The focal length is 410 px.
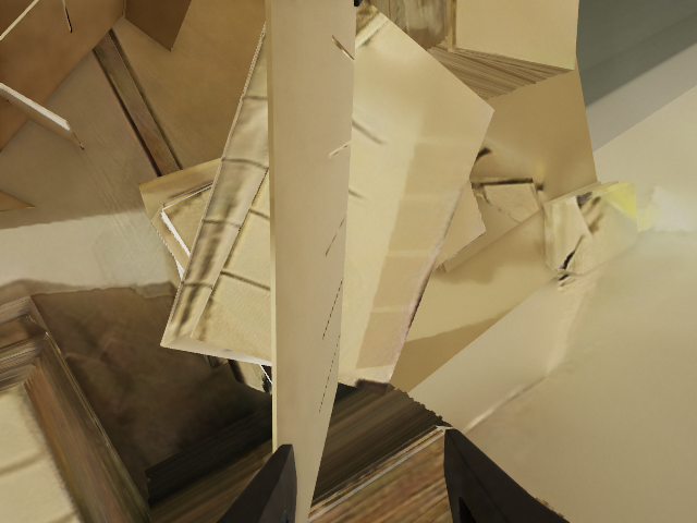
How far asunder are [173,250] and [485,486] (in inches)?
16.32

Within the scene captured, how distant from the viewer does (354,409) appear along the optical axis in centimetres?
55.6

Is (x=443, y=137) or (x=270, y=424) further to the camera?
(x=270, y=424)

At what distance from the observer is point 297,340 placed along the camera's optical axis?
0.553 ft

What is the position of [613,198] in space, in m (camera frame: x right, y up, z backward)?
(0.547, 0.129, -0.853)

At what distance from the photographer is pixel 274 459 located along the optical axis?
95 mm

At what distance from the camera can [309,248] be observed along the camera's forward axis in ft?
0.58

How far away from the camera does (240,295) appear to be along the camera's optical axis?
0.34 metres

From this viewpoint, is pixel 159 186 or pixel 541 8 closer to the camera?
pixel 159 186

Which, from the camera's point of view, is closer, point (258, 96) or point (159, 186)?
point (258, 96)

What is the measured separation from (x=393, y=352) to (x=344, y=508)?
5.86 inches

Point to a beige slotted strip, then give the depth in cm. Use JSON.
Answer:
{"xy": [300, 406], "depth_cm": 18.8}

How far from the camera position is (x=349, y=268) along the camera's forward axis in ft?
1.27

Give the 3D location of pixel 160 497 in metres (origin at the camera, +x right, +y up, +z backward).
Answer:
(-0.223, -0.279, -0.490)

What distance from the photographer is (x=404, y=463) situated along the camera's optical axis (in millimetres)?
413

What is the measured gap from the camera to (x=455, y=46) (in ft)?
1.40

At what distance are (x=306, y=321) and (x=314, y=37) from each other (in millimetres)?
114

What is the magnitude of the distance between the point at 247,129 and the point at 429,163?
0.594 ft
